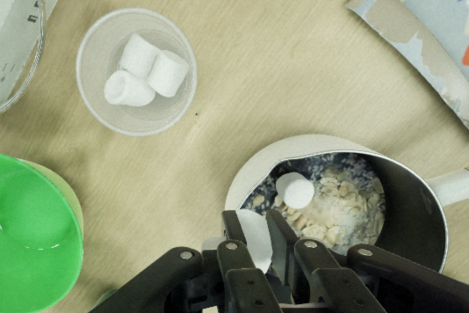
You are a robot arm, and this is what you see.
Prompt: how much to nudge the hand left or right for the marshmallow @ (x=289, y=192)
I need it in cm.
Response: right 5.4

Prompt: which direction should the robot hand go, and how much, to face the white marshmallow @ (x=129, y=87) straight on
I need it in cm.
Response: left 8.2; up 7.2

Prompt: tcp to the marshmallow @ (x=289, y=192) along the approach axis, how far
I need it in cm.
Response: 10.3

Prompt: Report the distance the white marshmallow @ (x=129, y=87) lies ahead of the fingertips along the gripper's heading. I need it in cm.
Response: 11.1

